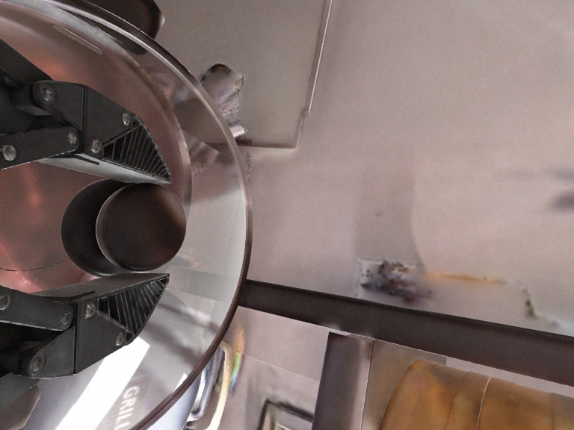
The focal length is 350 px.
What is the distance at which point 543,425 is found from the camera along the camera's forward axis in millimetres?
239

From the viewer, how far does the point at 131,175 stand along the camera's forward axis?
16.3cm

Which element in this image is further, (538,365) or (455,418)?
(455,418)

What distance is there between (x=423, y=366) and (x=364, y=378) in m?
0.102

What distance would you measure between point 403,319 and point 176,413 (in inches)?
17.58

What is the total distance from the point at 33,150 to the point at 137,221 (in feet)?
0.252

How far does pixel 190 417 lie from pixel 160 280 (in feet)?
1.771

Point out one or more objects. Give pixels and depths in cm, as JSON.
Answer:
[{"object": "steel shelf rack", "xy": [397, 343], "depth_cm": 23.0}]

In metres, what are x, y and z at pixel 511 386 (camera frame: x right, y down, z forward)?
(0.183, 0.140, 0.287)

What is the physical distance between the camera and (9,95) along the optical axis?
0.101 meters

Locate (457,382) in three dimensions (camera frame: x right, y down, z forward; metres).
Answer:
(0.141, 0.139, 0.291)

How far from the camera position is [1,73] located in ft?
0.307

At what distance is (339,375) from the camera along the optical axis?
25.6cm

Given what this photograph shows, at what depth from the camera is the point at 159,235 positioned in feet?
0.590

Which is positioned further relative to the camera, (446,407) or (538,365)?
(446,407)

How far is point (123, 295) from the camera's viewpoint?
14.3cm

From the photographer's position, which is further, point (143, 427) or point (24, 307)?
point (143, 427)

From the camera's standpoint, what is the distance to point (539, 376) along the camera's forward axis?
7.30 inches
